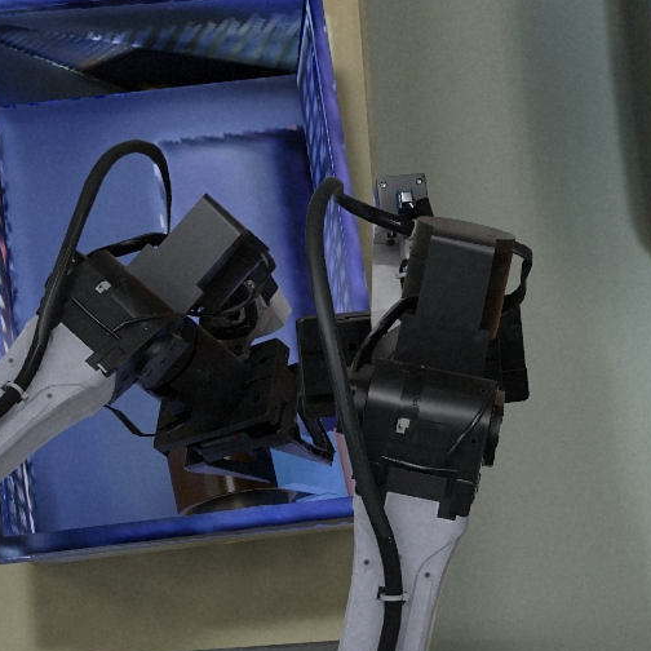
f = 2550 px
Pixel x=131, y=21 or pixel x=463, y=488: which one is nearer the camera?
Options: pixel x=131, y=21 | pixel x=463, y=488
pixel x=463, y=488
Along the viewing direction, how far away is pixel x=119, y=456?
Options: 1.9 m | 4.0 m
1.9 m
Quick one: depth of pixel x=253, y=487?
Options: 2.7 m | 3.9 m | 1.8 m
1.8 m
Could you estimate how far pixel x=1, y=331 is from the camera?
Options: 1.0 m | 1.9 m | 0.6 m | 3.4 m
1.9 m
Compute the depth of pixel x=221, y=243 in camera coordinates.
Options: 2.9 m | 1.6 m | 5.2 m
1.6 m
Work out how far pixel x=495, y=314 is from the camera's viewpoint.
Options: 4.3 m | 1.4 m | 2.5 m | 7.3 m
1.4 m
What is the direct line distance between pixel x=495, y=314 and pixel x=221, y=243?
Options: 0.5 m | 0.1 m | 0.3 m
0.3 m
